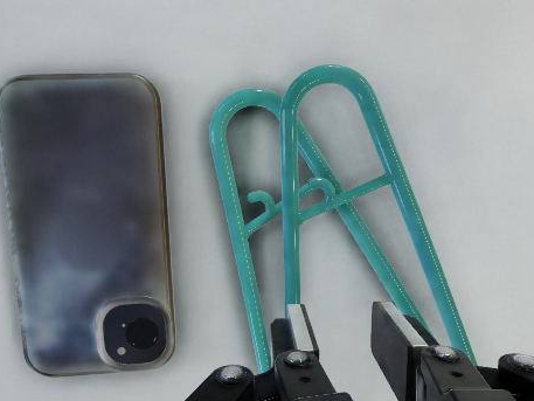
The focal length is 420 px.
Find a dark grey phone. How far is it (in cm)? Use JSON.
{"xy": [103, 241], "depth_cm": 21.4}
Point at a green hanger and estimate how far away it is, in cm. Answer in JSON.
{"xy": [458, 340], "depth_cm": 21.9}
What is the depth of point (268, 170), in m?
0.227
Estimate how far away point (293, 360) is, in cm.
11.4
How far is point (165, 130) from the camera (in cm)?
21.9
